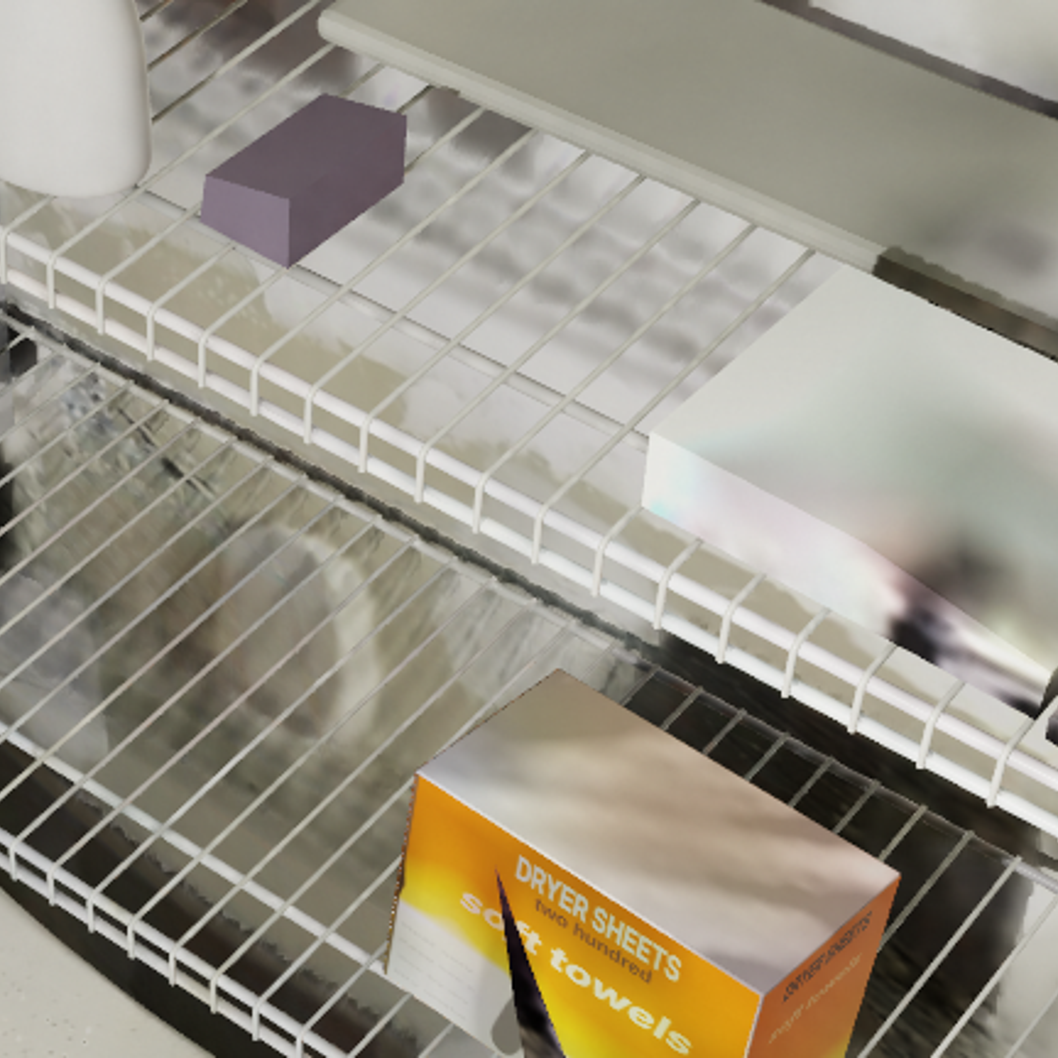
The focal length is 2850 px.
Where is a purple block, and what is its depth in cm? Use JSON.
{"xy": [263, 199], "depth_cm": 107.6}
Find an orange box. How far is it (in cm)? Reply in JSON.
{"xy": [640, 931], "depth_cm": 116.0}
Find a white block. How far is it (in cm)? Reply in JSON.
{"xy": [826, 471], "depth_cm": 94.6}
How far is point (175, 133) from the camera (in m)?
1.522
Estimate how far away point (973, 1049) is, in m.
1.509
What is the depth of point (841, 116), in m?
1.123
